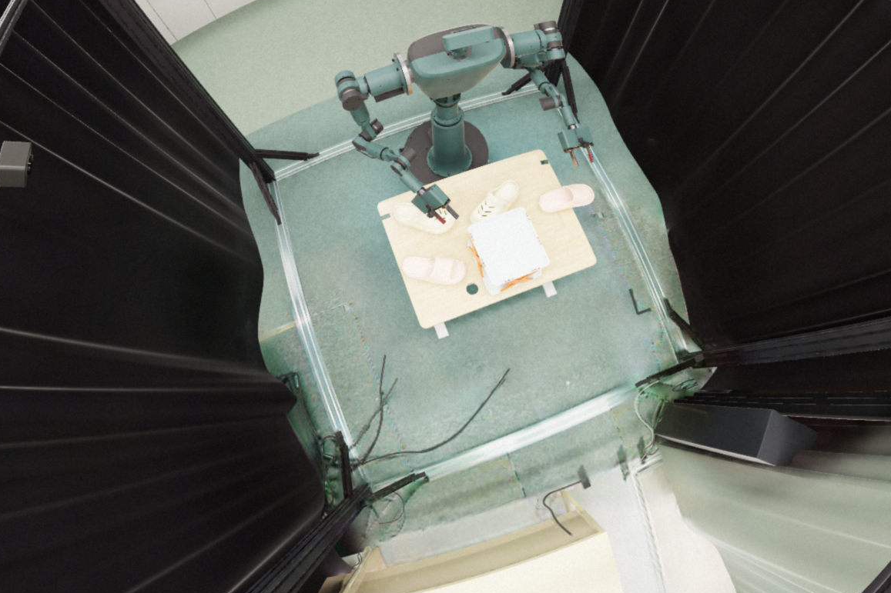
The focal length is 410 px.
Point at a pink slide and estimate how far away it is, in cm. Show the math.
Pixel: (430, 273)
Edges: (402, 266), (465, 273)
Apparent size = √((465 − 402)² + (273 − 266)²) = 63 px
True size ≈ 26.1 cm
Distance = focal length × true size ÷ apparent size = 410 × 26.1 ÷ 63 = 169.9 cm
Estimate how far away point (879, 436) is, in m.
0.91
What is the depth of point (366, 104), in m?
2.52
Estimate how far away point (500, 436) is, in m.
2.23
